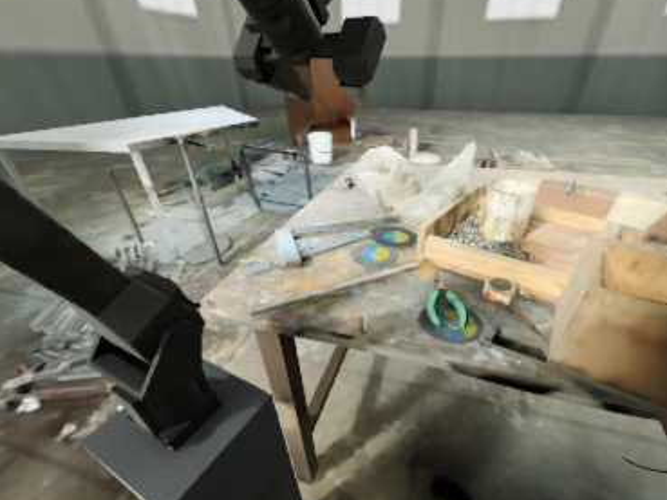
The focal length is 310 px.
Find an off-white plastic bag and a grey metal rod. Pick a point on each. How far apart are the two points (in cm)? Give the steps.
Off-white plastic bag: pixel (389, 168), depth ~ 73.5 cm
Grey metal rod: pixel (373, 278), depth ~ 54.6 cm
Difference across the image ~ 27.5 cm
Depth difference = 73.5 - 54.6 = 18.9 cm
Straight-line distance = sqrt(difference across the image**2 + depth difference**2) = sqrt(27.5**2 + 18.9**2) = 33.4 cm
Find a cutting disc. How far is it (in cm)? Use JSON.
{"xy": [478, 327], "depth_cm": 45.5}
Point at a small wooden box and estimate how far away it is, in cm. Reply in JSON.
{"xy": [637, 318], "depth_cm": 31.0}
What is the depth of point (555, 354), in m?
0.388
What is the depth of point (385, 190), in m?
0.790
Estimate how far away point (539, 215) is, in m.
0.723
